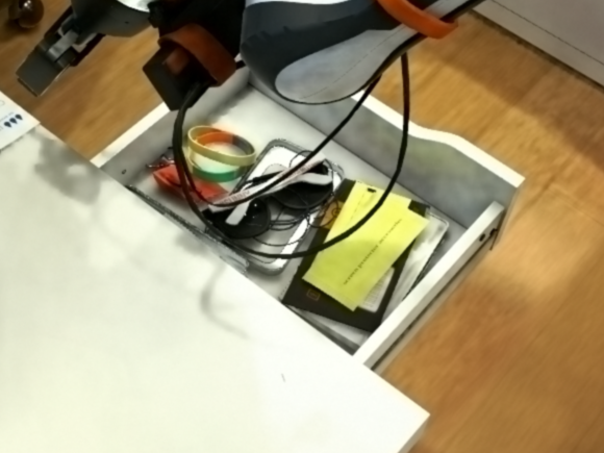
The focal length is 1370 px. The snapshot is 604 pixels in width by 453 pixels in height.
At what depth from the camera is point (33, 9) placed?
223.1 cm

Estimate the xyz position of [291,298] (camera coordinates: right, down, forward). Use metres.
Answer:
(-0.010, 0.066, 1.263)

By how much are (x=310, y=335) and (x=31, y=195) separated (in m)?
0.257

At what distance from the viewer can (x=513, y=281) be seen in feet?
6.859

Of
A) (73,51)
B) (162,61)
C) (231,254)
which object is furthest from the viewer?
(231,254)

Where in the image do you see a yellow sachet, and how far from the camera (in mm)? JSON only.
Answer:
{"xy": [355, 198], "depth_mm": 1336}

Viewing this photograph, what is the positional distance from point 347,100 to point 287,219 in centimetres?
13.2

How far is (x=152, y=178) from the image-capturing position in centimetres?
133.9

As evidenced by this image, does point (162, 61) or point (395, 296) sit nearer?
point (162, 61)

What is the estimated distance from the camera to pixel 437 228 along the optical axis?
52.61 inches

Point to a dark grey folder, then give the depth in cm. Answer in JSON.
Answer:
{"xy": [379, 296], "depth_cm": 126.9}

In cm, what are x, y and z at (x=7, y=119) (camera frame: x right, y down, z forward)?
(-25.0, -9.1, 116.8)

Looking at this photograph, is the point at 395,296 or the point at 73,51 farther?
the point at 395,296

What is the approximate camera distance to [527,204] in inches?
86.18

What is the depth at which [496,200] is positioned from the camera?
4.275 feet

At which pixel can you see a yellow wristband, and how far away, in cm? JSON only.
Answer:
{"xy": [238, 159], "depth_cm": 132.4}

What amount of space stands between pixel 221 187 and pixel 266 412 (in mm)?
362

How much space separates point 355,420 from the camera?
103.8 centimetres

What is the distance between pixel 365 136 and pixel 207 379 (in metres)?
0.407

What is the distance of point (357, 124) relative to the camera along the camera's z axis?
4.471ft
